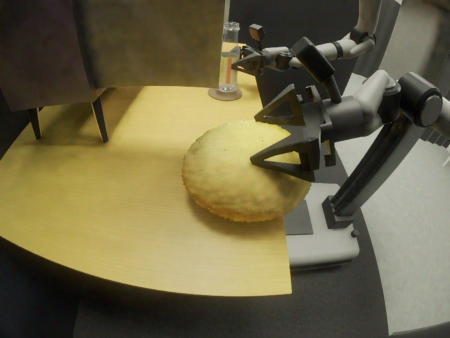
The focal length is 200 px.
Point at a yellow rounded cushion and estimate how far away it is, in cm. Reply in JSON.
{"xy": [238, 183], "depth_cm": 24.5}
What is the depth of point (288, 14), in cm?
112.5
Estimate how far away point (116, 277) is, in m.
0.237
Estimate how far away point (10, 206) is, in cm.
26.8
